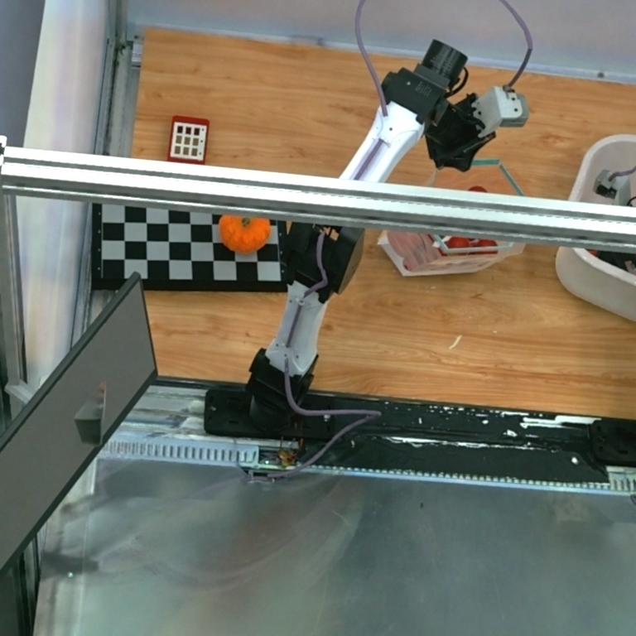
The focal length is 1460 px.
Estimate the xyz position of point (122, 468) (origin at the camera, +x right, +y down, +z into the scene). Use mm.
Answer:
(-289, 223, 2162)

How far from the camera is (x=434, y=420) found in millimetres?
2278

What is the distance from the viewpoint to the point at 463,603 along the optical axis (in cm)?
212.8

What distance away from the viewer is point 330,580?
211.7 cm

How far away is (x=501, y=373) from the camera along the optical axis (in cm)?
234.2

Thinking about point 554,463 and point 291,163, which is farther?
point 291,163

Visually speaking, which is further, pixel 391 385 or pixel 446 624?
pixel 391 385

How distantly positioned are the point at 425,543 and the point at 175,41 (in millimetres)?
1022

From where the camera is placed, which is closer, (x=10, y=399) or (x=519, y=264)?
(x=10, y=399)

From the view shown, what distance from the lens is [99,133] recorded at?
2.528 meters

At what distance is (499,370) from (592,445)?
0.623ft

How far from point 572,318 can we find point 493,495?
0.365m

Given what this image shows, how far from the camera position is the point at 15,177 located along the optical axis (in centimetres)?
120.2

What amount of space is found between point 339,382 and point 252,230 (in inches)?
10.87

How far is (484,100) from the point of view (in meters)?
2.060

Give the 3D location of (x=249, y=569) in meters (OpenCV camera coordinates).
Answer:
(-0.099, 0.364, 2.109)

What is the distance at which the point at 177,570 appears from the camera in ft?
6.865
